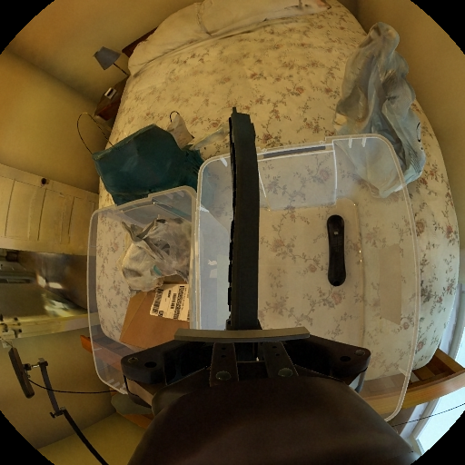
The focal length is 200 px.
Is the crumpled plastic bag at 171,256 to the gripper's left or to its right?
left
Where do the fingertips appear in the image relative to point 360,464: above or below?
above
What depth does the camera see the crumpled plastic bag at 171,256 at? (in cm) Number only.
46.6
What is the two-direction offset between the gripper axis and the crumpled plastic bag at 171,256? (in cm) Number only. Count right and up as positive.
[-15.6, 6.1]
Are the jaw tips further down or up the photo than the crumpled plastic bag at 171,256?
down
